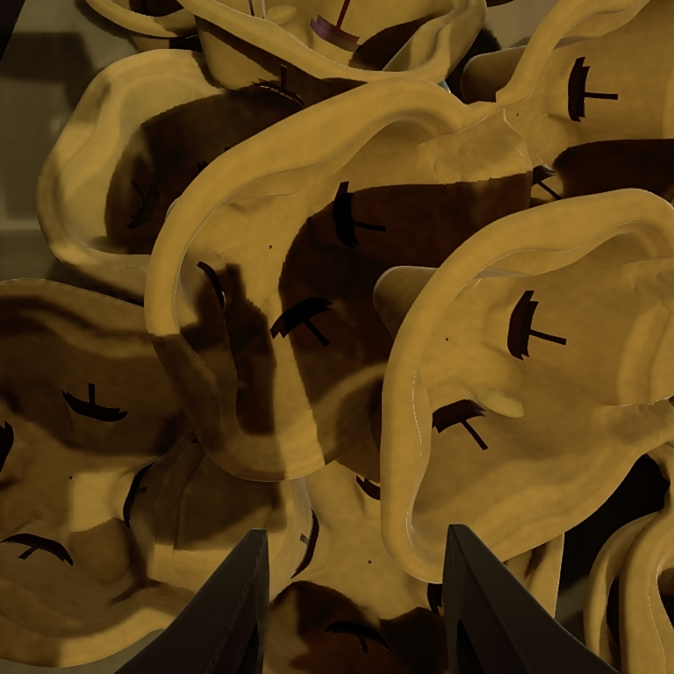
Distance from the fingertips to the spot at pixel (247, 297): 119 millimeters.
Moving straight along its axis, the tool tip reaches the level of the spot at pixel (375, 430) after 84 millimeters.
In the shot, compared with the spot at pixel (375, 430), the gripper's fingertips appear lower.
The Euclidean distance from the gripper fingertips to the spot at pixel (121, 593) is 125 millimeters.
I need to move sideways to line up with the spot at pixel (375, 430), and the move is 7 millimeters right.
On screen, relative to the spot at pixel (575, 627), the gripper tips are higher.
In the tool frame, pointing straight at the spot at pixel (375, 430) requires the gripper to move down.
